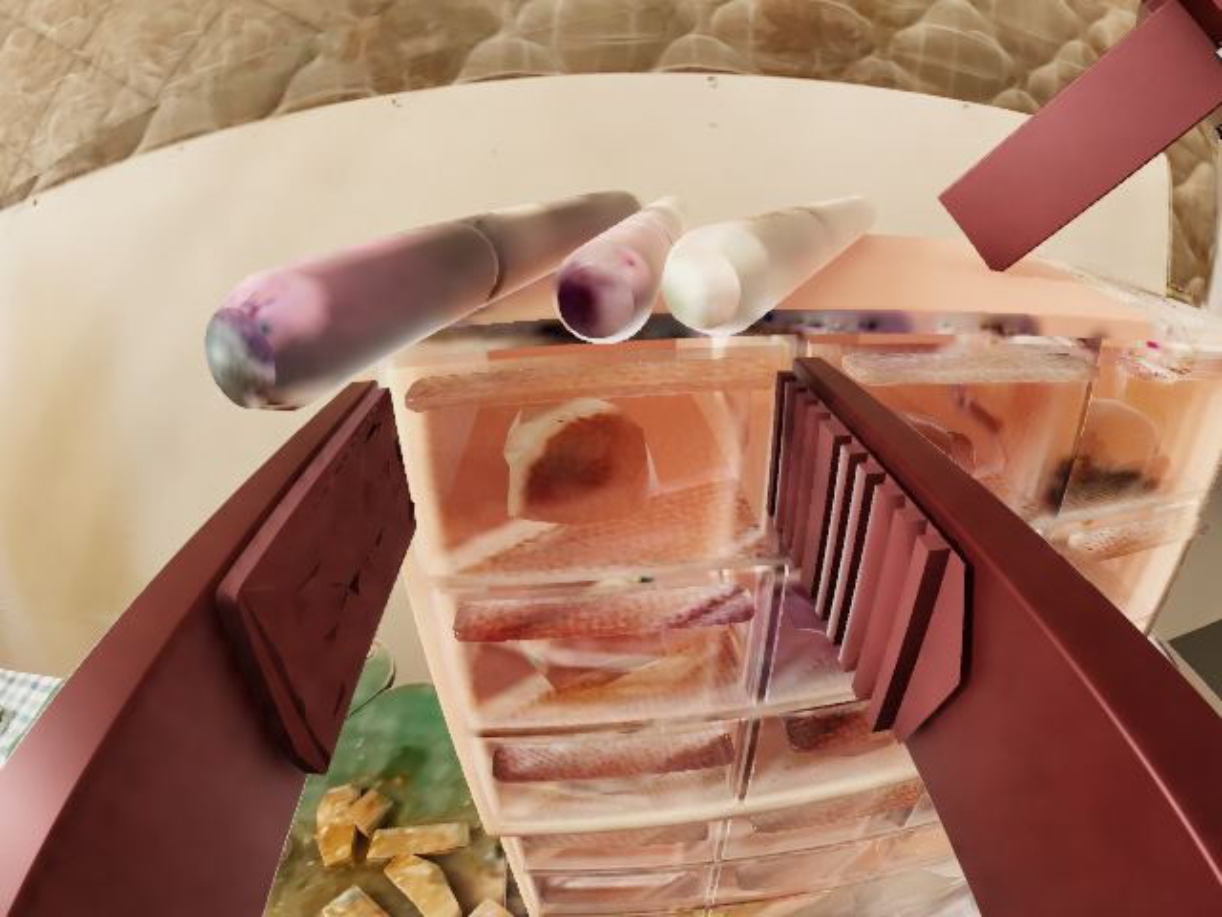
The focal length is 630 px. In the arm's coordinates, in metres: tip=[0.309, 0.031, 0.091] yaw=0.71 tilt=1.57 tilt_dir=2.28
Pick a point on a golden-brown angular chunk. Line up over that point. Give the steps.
Golden-brown angular chunk: pixel (417, 883)
Spot straight below the gripper: (600, 612)
Gap right in the picture ≈ -0.083 m
Gap up in the picture ≈ 0.038 m (measured parallel to the ground, though from here the point appears below the landing spot)
Picture right, in the arm's axes = (cos(yaw), sin(yaw)) = (cos(0.71), sin(0.71)) = (0.758, 0.652)
Picture up, in the arm's axes = (-sin(yaw), cos(yaw)) = (-0.652, 0.758)
Move = gap right × picture right + gap up × picture up = -0.083 × (0.758, 0.652) + 0.038 × (-0.652, 0.758) = (-0.088, -0.025) m
Target = tip + move = (0.309, 0.031) + (-0.088, -0.025) = (0.221, 0.006) m
Length of the move = √((-0.088)² + (-0.025)²) = 0.091 m
Lined up already (within 0.02 m)? 0.091 ≥ 0.02, so no
